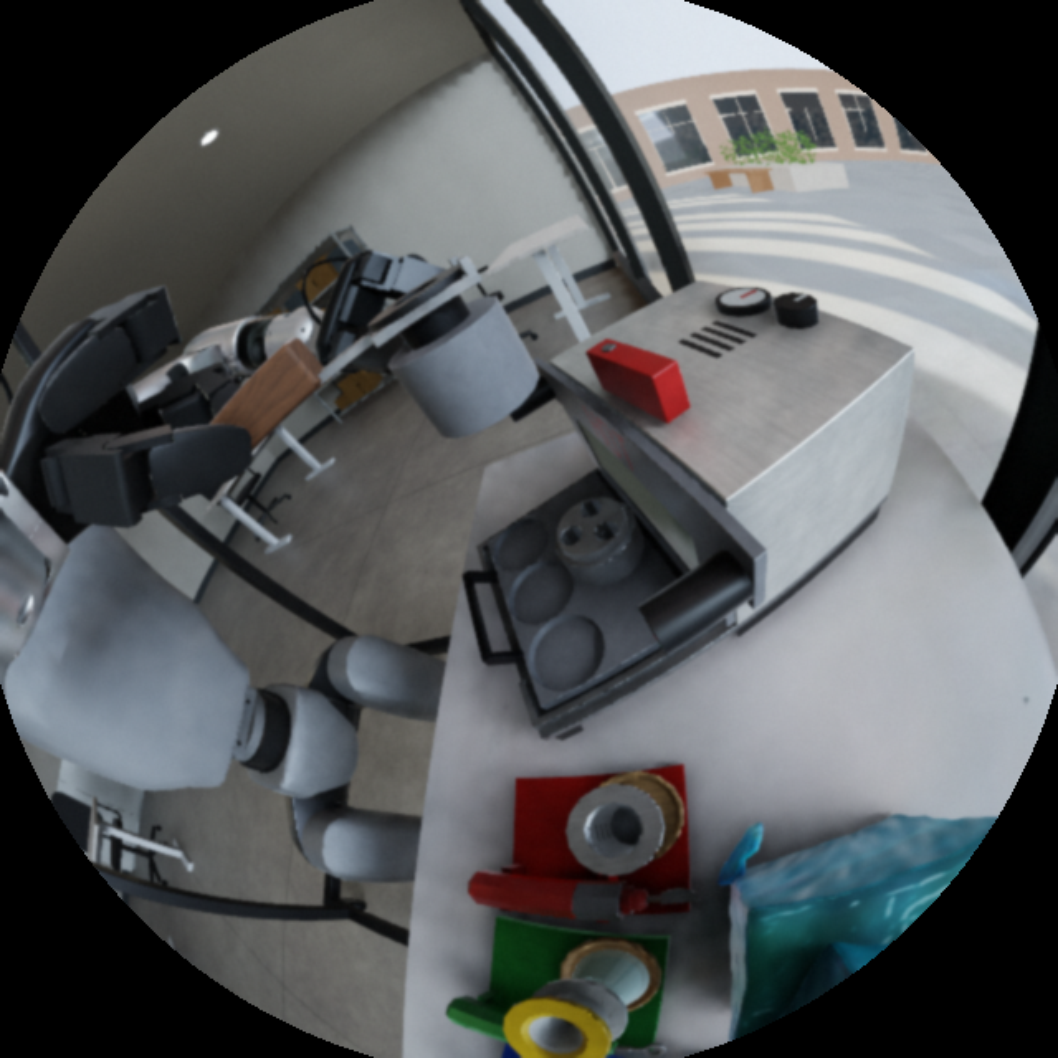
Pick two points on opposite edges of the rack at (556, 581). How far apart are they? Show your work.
Physical size ~ 11.2 cm
Edges: (479, 653), (651, 544)
Apparent size = sqrt((651 - 479)**2 + (653 - 544)**2) = 204 px
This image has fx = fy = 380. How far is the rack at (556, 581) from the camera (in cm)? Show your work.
Depth = focal length * physical size / apparent size = 380 * 11.2 / 204 = 20.9 cm
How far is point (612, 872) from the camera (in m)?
0.101
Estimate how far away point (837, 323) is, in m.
0.115
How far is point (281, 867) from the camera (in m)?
0.898
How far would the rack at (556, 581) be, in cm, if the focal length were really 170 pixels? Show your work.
Depth = focal length * physical size / apparent size = 170 * 11.2 / 204 = 9.3 cm
